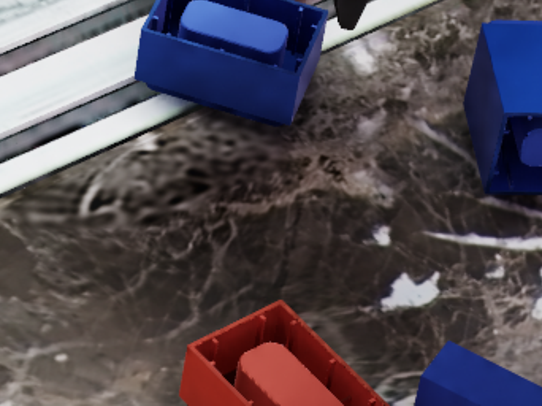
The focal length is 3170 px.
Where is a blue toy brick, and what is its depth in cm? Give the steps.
Location: (526, 137)
Edges: (537, 194), (540, 20)
Size in the image = √((540 − 537)² + (194 − 20)²) = 174 px
Actual size ≈ 5.0 cm
Distance = focal length × actual size ÷ size in the image = 3170 × 5.0 ÷ 174 = 91.1 cm
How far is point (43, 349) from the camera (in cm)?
84.2
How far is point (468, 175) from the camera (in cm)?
91.2
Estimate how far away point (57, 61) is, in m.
0.929
